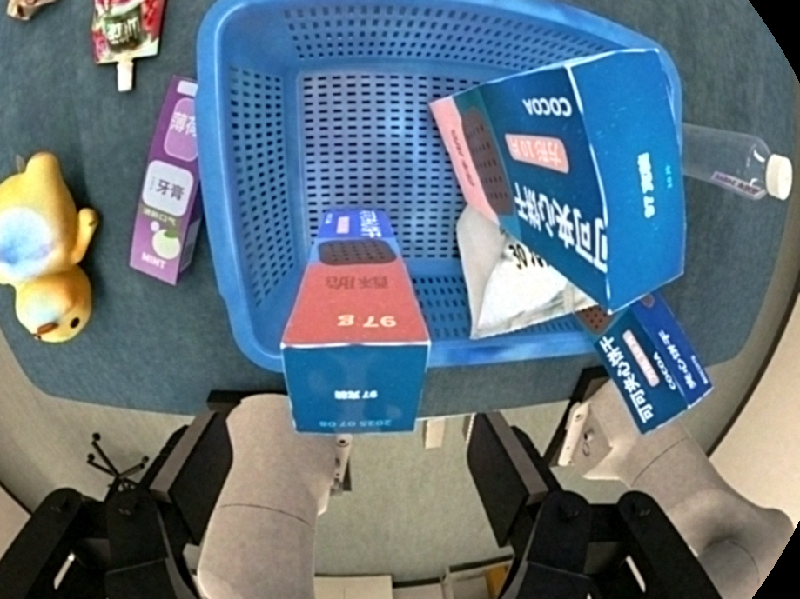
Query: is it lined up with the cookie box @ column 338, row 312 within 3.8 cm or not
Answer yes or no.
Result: Yes.
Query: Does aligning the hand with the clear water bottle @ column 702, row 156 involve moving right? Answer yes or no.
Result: Yes.
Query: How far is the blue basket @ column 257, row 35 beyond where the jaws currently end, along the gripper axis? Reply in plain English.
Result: The fingertips would draw even with the blue basket @ column 257, row 35 after a forward move of 12.4 cm.
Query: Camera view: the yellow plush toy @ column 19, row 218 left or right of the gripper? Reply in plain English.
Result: Relative to the gripper, the yellow plush toy @ column 19, row 218 is on the left.
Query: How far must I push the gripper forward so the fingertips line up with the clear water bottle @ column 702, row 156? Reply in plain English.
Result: The clear water bottle @ column 702, row 156 lies ahead of the gripper tips, along the gripper axis, by 12.5 cm.
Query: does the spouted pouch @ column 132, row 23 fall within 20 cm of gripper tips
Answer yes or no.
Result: No.
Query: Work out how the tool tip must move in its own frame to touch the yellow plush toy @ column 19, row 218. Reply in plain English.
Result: In the gripper frame, the offset from the fingertips to the yellow plush toy @ column 19, row 218 is 30.3 cm left, 8.5 cm up and 12.6 cm forward.
